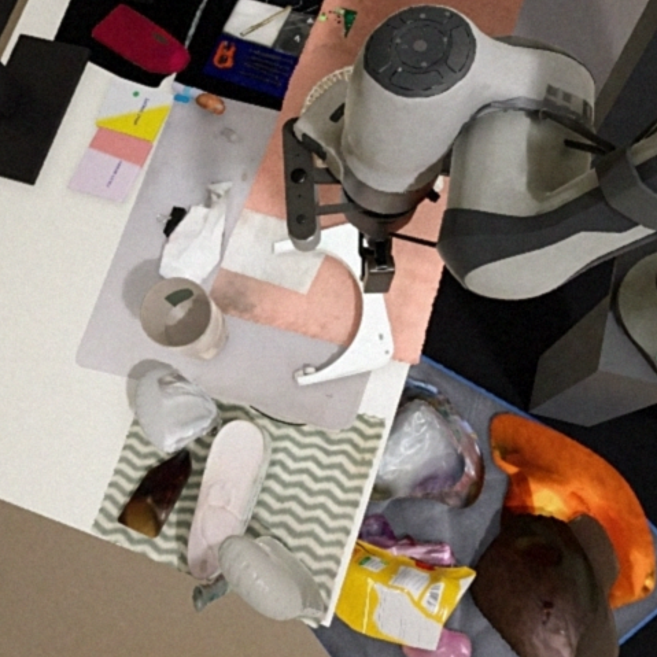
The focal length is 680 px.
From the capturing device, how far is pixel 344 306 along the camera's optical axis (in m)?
0.92

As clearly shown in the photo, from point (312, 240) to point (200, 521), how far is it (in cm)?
39.5

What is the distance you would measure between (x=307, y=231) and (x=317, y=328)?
326 mm

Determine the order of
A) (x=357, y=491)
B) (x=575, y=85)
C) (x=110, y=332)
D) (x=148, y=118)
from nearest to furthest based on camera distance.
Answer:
(x=575, y=85)
(x=357, y=491)
(x=110, y=332)
(x=148, y=118)

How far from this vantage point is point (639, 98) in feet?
4.55

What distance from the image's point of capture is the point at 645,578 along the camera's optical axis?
1.12 meters

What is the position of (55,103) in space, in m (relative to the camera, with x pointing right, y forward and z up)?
(-0.420, 1.023, 0.346)

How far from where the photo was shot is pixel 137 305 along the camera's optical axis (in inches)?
37.29

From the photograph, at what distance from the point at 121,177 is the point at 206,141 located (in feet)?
0.45

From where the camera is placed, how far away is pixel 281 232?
3.120 feet

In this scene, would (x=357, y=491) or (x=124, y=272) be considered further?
(x=124, y=272)

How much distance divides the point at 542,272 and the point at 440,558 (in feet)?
2.65

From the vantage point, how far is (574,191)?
41.0 centimetres

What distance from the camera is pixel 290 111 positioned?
99.4 centimetres

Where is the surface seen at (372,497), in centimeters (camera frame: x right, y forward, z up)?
(7.0, 112.6, -27.5)

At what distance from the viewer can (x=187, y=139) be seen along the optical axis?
1002mm

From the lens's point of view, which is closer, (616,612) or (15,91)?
(15,91)
